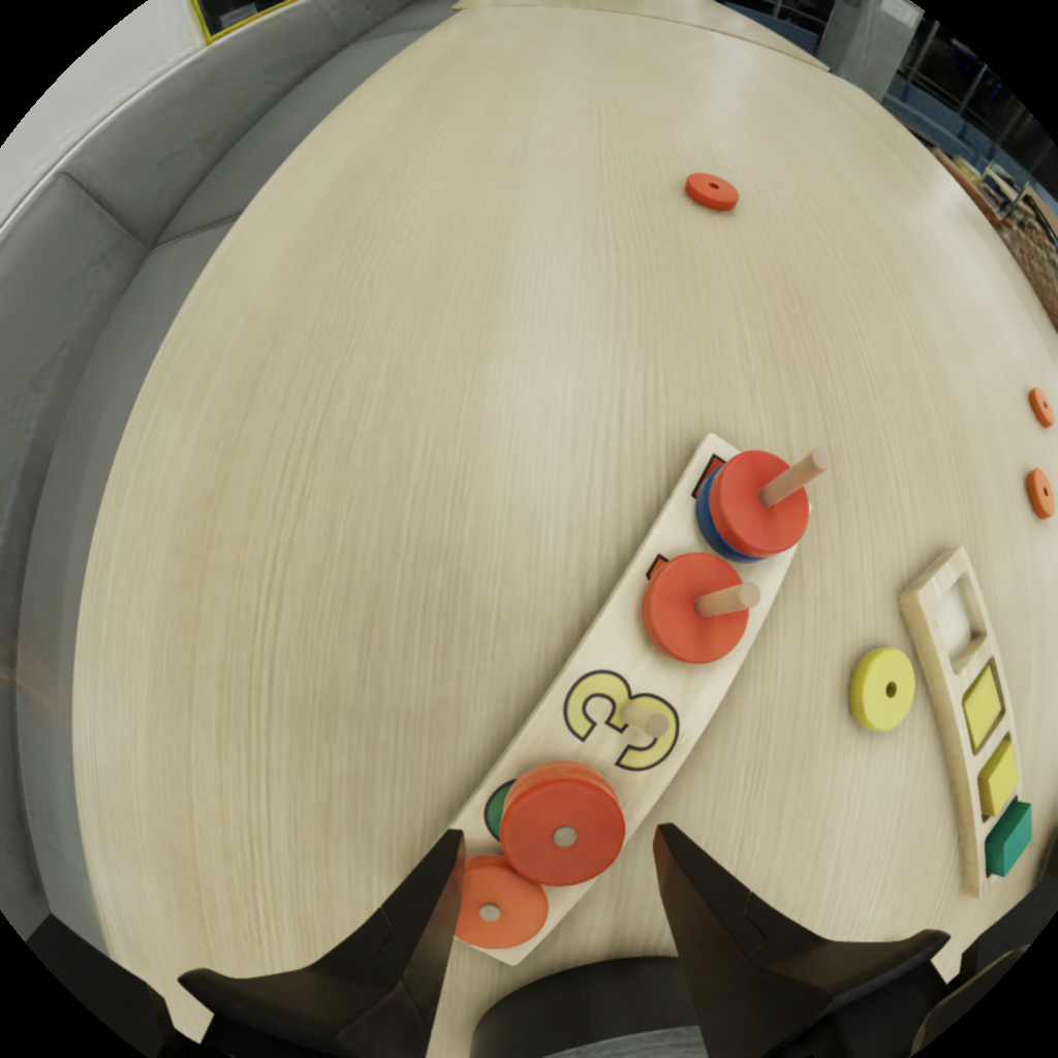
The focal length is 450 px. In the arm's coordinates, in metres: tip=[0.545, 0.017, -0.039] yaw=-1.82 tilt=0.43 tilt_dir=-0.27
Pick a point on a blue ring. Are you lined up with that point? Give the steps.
Blue ring: pixel (711, 534)
Spot straight below the gripper: (558, 831)
Error right in the picture ~ 0.054 m
Error up in the picture ~ 0.091 m
Picture right, in the arm's axes = (cos(yaw), sin(yaw)) = (cos(-1.82), sin(-1.82)) = (-0.247, -0.969)
Picture up, in the arm's axes = (-sin(yaw), cos(yaw)) = (0.969, -0.247)
Move = error right * picture right + error up * picture up = 0.054 * (-0.247, -0.969) + 0.091 * (0.969, -0.247) = (0.075, -0.075) m
New position = tip + move = (0.545, 0.017) + (0.075, -0.075) = (0.620, -0.058) m
Distance to move = sqrt(0.075**2 + (-0.075)**2) = 0.106 m
Lined up (within 0.02 m)? 0.106 >= 0.02, so no
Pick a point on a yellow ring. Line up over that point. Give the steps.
Yellow ring: pixel (894, 673)
Spot straight below the gripper: (558, 831)
Error right in the picture ~ 0.148 m
Error up in the picture ~ 0.032 m
Picture right, in the arm's axes = (cos(yaw), sin(yaw)) = (cos(-1.82), sin(-1.82)) = (-0.247, -0.969)
Picture up, in the arm's axes = (-sin(yaw), cos(yaw)) = (0.969, -0.247)
Move = error right * picture right + error up * picture up = 0.148 * (-0.247, -0.969) + 0.032 * (0.969, -0.247) = (-0.006, -0.151) m
New position = tip + move = (0.545, 0.017) + (-0.006, -0.151) = (0.539, -0.134) m
Distance to move = sqrt((-0.006)**2 + (-0.151)**2) = 0.151 m
Lined up already (within 0.02 m)? 0.151 >= 0.02, so no
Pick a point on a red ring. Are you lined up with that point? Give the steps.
Red ring: pixel (736, 481)
Spot straight below the gripper: (558, 831)
Error right in the picture ~ 0.060 m
Error up in the picture ~ 0.106 m
Picture right, in the arm's axes = (cos(yaw), sin(yaw)) = (cos(-1.82), sin(-1.82)) = (-0.247, -0.969)
Picture up, in the arm's axes = (-sin(yaw), cos(yaw)) = (0.969, -0.247)
Move = error right * picture right + error up * picture up = 0.060 * (-0.247, -0.969) + 0.106 * (0.969, -0.247) = (0.088, -0.084) m
New position = tip + move = (0.545, 0.017) + (0.088, -0.084) = (0.633, -0.067) m
Distance to move = sqrt(0.088**2 + (-0.084)**2) = 0.122 m
Lined up (within 0.02 m)? 0.122 >= 0.02, so no
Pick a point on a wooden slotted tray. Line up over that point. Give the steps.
Wooden slotted tray: pixel (948, 584)
Spot straight below the gripper: (558, 831)
Error right in the picture ~ 0.192 m
Error up in the picture ~ 0.068 m
Picture right, in the arm's axes = (cos(yaw), sin(yaw)) = (cos(-1.82), sin(-1.82)) = (-0.247, -0.969)
Picture up, in the arm's axes = (-sin(yaw), cos(yaw)) = (0.969, -0.247)
Move = error right * picture right + error up * picture up = 0.192 * (-0.247, -0.969) + 0.068 * (0.969, -0.247) = (0.018, -0.203) m
New position = tip + move = (0.545, 0.017) + (0.018, -0.203) = (0.563, -0.186) m
Distance to move = sqrt(0.018**2 + (-0.203)**2) = 0.204 m
Lined up already (within 0.02 m)? 0.204 >= 0.02, so no
